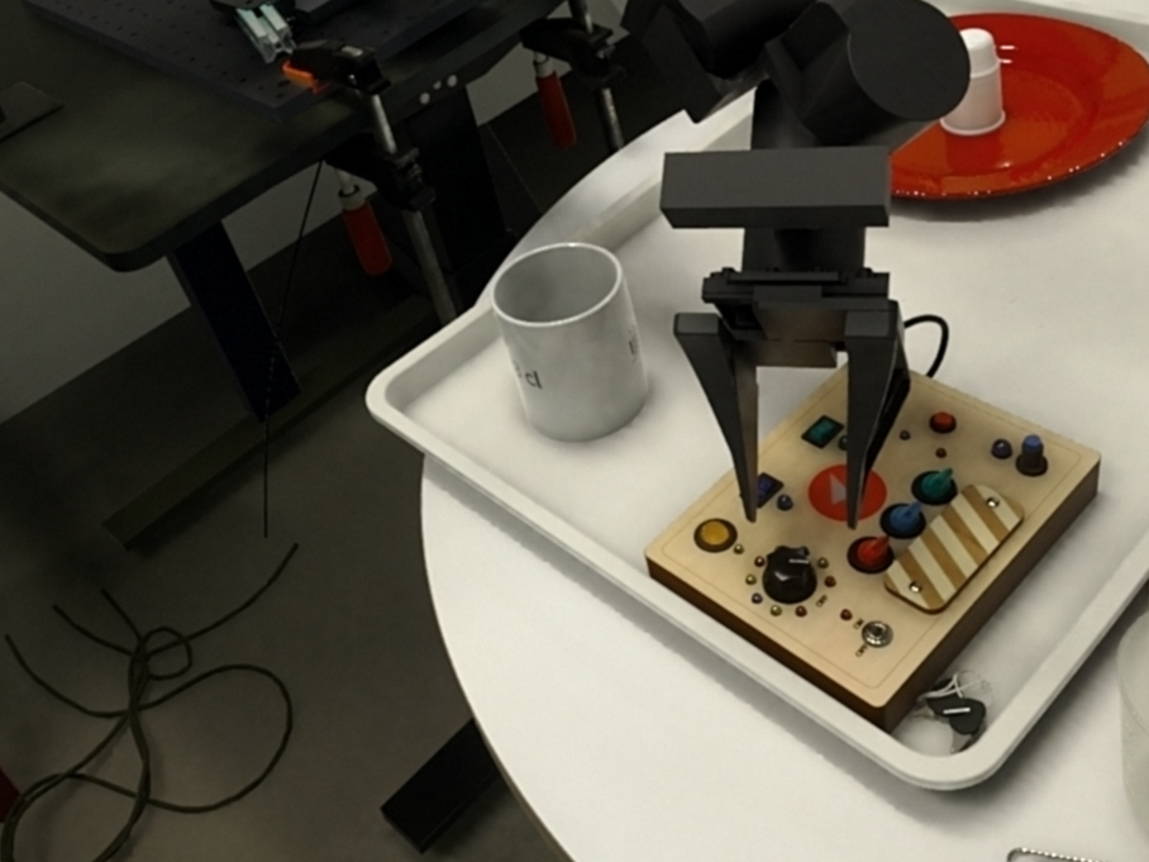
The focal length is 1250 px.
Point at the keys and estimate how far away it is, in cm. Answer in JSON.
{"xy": [944, 699], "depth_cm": 58.6}
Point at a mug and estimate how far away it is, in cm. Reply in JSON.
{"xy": [554, 351], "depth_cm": 73.3}
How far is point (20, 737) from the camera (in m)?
1.653
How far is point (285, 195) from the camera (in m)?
2.396
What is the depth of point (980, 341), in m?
0.769
